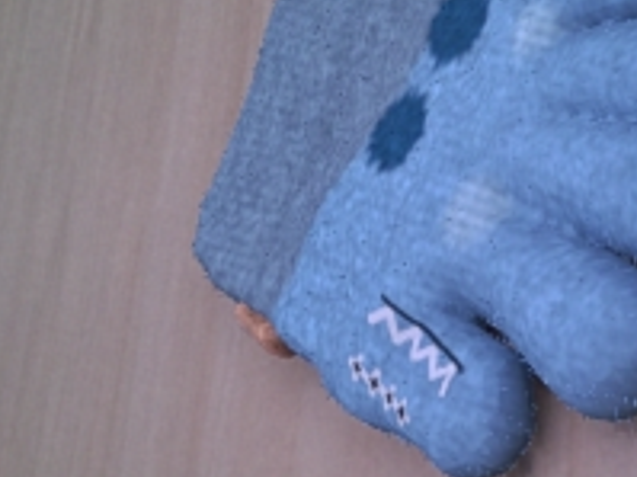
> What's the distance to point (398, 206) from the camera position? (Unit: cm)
28.6 centimetres
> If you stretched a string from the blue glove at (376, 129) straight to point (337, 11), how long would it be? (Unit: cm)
3.0 centimetres
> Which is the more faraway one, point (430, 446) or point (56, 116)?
Point (56, 116)
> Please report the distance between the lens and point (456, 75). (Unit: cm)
28.6 centimetres
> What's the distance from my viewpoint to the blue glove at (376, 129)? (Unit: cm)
30.0 centimetres
